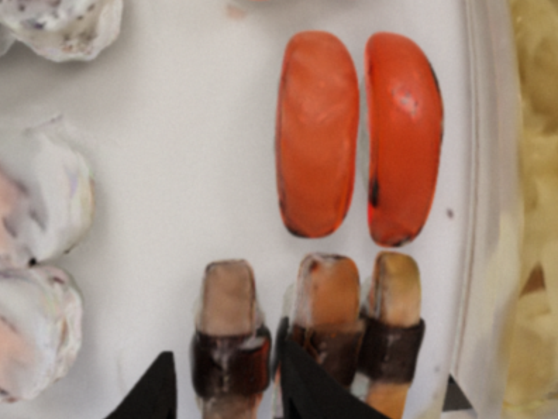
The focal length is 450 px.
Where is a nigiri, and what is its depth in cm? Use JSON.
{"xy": [216, 368], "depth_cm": 12.1}
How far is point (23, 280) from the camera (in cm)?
11.4
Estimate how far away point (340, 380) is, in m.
0.12
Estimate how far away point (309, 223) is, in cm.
12.7
